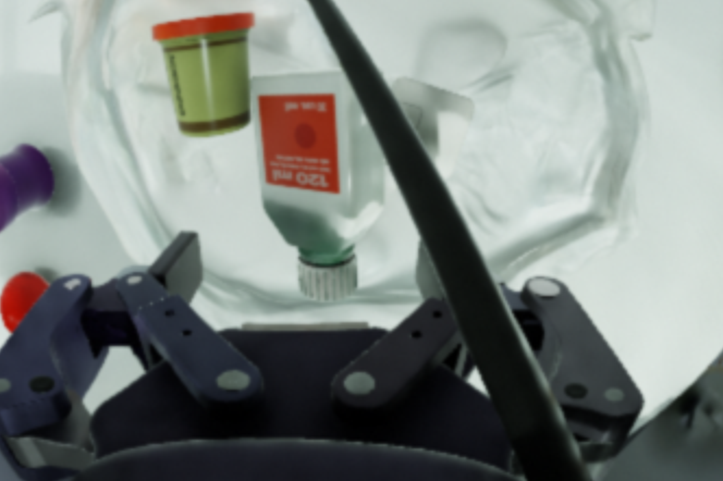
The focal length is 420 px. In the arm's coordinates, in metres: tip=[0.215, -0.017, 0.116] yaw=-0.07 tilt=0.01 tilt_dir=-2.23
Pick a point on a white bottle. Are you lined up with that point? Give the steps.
White bottle: at (347, 179)
Going straight down, the gripper lands at: (310, 222)
Error right in the picture ≈ 0.015 m
Error up in the picture ≈ 0.025 m
Picture right, in the arm's axes = (cos(yaw), sin(yaw)) = (cos(-0.07), sin(-0.07)) = (0.998, -0.070)
Picture up, in the arm's axes = (-sin(yaw), cos(yaw)) = (0.070, 0.998)
Move = error right · picture right + error up · picture up = 0.015 · (0.998, -0.070) + 0.025 · (0.070, 0.998) = (0.017, 0.024) m
Goal = tip + move = (0.215, -0.017) + (0.017, 0.024) = (0.232, 0.007) m
Distance to move = √(0.017² + 0.024²) = 0.029 m
Lined up (within 0.02 m)? 0.029 ≥ 0.02, so no
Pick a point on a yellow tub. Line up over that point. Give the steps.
Yellow tub: at (210, 70)
Going straight down, the gripper lands at: (310, 222)
Error right in the picture ≈ -0.045 m
Error up in the picture ≈ 0.070 m
Picture right, in the arm's axes = (cos(yaw), sin(yaw)) = (cos(-0.07), sin(-0.07)) = (0.998, -0.070)
Picture up, in the arm's axes = (-sin(yaw), cos(yaw)) = (0.070, 0.998)
Move = error right · picture right + error up · picture up = -0.045 · (0.998, -0.070) + 0.070 · (0.070, 0.998) = (-0.040, 0.073) m
Goal = tip + move = (0.215, -0.017) + (-0.040, 0.073) = (0.175, 0.056) m
Distance to move = √((-0.040)² + 0.073²) = 0.083 m
Lined up before moving (within 0.02 m)? 0.083 ≥ 0.02, so no
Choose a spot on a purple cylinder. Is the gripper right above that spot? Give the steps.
Purple cylinder: at (38, 173)
Going straight down, the gripper lands at: (310, 222)
Error right in the picture ≈ -0.172 m
Error up in the picture ≈ 0.016 m
Picture right, in the arm's axes = (cos(yaw), sin(yaw)) = (cos(-0.07), sin(-0.07)) = (0.998, -0.070)
Picture up, in the arm's axes = (-sin(yaw), cos(yaw)) = (0.070, 0.998)
Move = error right · picture right + error up · picture up = -0.172 · (0.998, -0.070) + 0.016 · (0.070, 0.998) = (-0.171, 0.028) m
Goal = tip + move = (0.215, -0.017) + (-0.171, 0.028) = (0.044, 0.011) m
Distance to move = √((-0.171)² + 0.028²) = 0.173 m
Lined up (within 0.02 m)? 0.173 ≥ 0.02, so no
